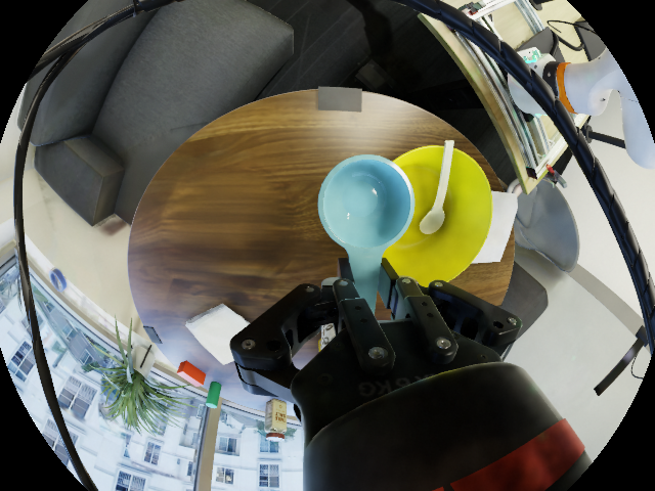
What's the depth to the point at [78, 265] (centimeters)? 57.3 centimeters
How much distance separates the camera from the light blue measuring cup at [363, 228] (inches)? 7.0 inches
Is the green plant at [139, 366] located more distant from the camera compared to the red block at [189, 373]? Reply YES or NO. YES
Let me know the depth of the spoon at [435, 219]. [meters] 0.297 meters
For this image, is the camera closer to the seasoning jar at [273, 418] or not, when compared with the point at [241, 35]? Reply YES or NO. YES
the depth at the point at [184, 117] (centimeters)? 72.7 centimeters
